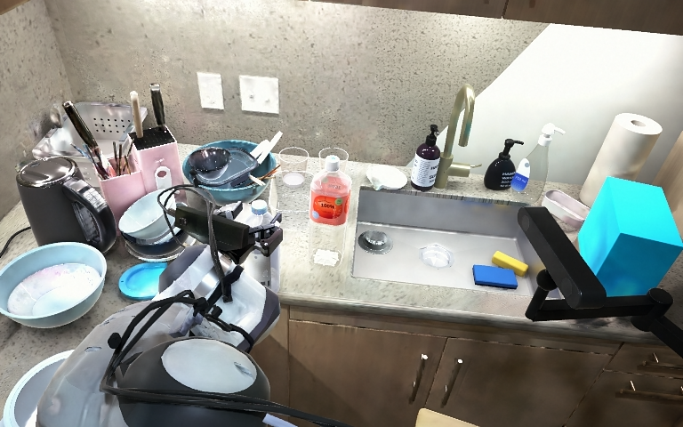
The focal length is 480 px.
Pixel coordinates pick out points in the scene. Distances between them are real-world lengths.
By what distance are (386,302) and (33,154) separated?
1042 mm

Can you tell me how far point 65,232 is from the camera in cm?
110.3

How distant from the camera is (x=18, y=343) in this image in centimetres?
100.1

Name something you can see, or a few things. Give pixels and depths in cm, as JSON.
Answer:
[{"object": "dark bowl", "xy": [216, 158], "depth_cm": 137.2}, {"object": "light blue bowl", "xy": [40, 262], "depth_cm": 109.3}, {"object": "clear soap bottle", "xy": [536, 174], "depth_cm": 143.7}, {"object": "beige handled utensil", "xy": [139, 124], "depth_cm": 118.7}]

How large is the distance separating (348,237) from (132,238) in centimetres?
55.8

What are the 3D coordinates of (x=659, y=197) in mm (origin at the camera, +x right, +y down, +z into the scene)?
(775, -40, 1176)

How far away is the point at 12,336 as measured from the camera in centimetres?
101.3

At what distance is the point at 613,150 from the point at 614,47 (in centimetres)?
28.7

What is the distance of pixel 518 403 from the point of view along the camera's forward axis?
1.388 meters

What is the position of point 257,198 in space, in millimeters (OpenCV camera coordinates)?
(-250, -44, 1435)

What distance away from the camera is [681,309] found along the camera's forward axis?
3.955 feet

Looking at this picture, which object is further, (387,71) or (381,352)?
(387,71)

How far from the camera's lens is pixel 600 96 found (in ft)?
4.714

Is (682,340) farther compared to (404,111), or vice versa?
(404,111)

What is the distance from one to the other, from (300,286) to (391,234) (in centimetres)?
50.2

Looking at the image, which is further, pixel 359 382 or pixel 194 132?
pixel 194 132

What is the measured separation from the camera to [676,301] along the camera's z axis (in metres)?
1.226

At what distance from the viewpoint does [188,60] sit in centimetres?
145.5
